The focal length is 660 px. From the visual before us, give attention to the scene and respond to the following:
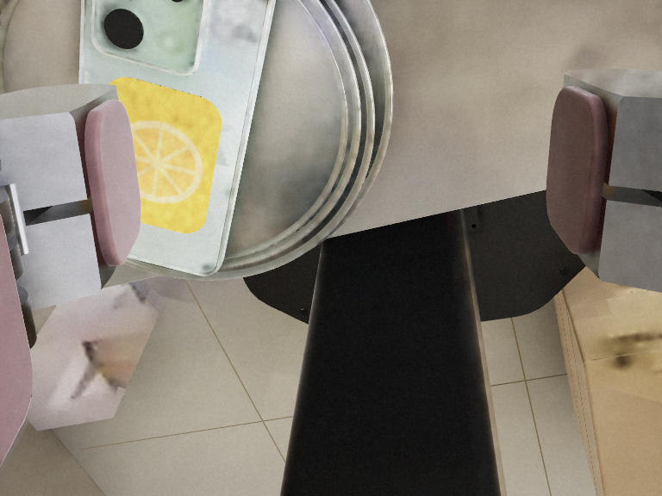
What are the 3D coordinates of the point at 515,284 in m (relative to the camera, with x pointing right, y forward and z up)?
(0.261, 0.940, -0.052)

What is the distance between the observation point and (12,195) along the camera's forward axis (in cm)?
10.8

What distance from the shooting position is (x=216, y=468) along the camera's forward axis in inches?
65.35

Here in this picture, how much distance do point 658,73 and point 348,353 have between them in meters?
0.398

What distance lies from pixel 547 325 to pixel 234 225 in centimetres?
108.1

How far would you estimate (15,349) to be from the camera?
7.9 centimetres

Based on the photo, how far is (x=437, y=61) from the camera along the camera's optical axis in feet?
1.136

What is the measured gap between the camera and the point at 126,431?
5.268 ft

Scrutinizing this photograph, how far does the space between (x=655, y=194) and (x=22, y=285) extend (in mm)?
110

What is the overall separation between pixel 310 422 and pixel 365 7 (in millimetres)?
291

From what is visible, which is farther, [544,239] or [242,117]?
[544,239]

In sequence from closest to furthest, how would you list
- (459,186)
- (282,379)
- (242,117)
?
(242,117) → (459,186) → (282,379)

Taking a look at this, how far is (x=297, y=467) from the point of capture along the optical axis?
0.437 meters

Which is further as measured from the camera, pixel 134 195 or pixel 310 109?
pixel 310 109

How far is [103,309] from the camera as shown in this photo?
1326 mm

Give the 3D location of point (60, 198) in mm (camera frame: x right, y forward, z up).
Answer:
(-46, 112, 8)

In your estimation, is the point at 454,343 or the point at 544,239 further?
the point at 544,239

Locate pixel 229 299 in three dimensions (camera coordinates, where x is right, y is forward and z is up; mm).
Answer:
(-204, 1335, -103)

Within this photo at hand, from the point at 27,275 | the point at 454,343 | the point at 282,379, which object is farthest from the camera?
the point at 282,379

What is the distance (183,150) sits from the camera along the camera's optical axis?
0.309 m

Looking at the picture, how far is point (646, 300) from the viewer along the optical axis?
3.002ft

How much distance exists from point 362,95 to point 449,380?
23.6 cm

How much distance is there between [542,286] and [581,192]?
858mm
